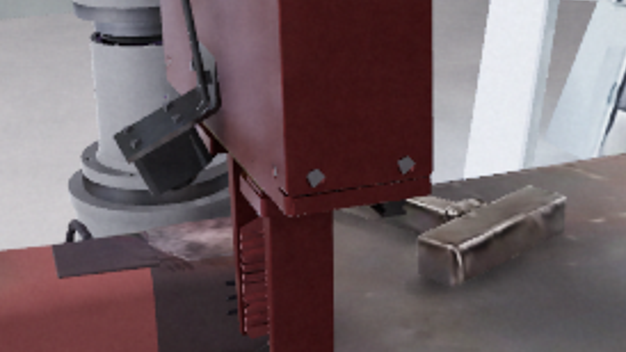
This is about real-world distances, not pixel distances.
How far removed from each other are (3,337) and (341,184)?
21.0 cm

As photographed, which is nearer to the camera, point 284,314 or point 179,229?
point 284,314

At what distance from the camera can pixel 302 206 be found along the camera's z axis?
0.303 metres

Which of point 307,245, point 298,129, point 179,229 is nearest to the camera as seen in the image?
point 298,129

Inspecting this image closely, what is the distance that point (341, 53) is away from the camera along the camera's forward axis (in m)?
0.292

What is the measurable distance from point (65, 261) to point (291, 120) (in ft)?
0.712

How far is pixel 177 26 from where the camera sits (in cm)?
40.9

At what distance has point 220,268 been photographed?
0.480 meters

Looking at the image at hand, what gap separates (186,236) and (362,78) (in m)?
0.221

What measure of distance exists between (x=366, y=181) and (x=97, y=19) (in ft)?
1.886

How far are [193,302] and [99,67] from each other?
1.430 feet

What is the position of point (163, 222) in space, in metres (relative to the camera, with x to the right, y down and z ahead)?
(-0.119, 0.038, 0.868)

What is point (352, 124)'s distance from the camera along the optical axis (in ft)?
0.985

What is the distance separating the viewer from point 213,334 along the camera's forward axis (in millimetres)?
486

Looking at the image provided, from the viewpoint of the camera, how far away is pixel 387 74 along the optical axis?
29.9cm

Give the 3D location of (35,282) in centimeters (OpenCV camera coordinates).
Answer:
(-11.8, 4.6, 45.9)

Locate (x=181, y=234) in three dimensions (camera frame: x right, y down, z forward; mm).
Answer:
(-60, 27, 501)

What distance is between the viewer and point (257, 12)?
11.89 inches

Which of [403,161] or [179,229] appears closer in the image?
[403,161]

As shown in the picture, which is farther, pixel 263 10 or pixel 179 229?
pixel 179 229

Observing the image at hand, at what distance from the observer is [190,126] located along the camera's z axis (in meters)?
0.356

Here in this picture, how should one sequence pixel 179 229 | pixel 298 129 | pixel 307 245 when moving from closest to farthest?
pixel 298 129 < pixel 307 245 < pixel 179 229
